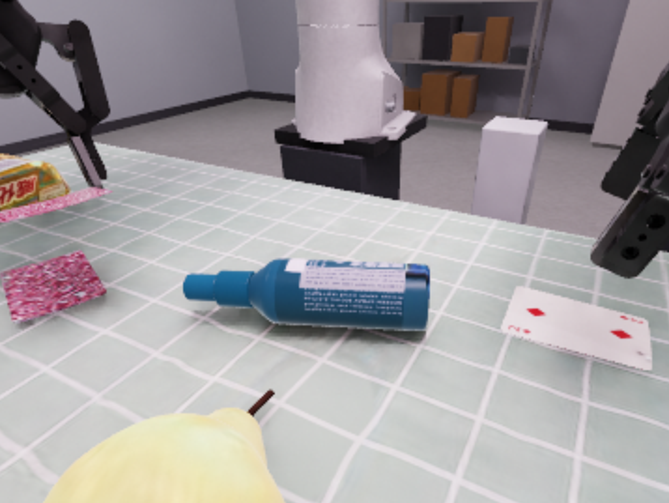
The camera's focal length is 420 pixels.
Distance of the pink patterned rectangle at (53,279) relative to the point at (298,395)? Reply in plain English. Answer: About 9.2 in.
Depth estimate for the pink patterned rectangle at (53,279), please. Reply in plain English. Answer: Maybe 13.6 in.
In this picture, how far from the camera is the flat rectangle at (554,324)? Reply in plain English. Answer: Approximately 10.2 in.
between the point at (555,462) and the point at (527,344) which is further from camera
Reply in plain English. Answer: The more distant is the point at (527,344).
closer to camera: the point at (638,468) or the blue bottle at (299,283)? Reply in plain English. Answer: Closer: the point at (638,468)
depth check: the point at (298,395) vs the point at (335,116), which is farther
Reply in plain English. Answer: The more distant is the point at (335,116).
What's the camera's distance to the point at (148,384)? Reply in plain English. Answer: Around 9.5 in.
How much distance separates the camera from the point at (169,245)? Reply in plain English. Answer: 15.4 in or so.
